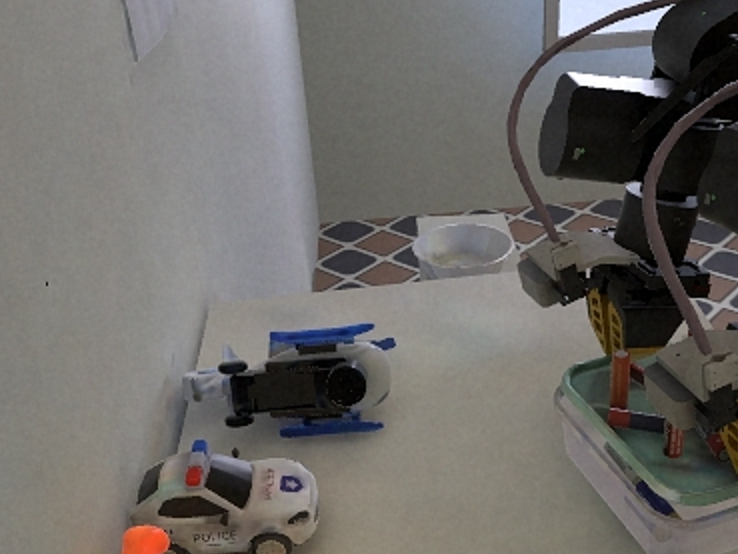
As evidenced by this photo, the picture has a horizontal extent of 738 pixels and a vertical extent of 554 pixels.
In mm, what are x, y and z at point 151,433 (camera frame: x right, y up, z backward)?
(-180, -130, -737)

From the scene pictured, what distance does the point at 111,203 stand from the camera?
0.69m

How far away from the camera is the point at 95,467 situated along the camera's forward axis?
0.59 meters

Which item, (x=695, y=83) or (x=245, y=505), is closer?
(x=695, y=83)

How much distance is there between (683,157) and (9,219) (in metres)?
0.45

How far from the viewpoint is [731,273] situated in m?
2.50

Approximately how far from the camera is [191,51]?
1054 millimetres

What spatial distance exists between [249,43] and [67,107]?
1.01 meters

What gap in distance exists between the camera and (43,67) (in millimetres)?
574

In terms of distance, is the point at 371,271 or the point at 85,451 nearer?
the point at 85,451

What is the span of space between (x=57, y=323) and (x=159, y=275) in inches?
10.29

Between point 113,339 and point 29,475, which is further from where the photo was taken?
point 113,339

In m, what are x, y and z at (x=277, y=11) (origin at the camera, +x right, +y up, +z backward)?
(-0.210, 0.612, -2.131)

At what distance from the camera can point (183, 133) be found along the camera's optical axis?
0.97m

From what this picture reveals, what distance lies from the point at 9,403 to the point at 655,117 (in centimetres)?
44.0

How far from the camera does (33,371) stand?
1.669 ft

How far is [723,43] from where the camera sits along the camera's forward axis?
588mm
